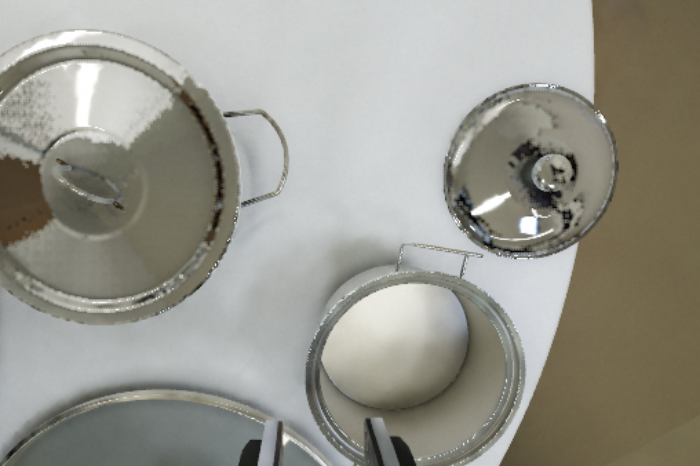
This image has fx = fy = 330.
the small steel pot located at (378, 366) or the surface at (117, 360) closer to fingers The small steel pot located at (378, 366)
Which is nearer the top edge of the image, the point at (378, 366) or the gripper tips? The point at (378, 366)
